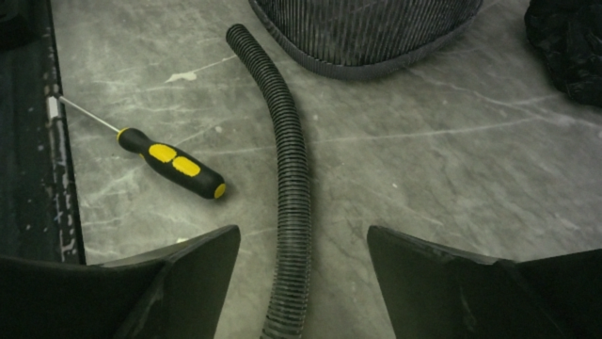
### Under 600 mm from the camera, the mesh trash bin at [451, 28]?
Yes.

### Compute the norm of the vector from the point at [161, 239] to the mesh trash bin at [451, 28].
349 mm

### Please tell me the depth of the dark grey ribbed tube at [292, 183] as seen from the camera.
Maybe 183 mm.

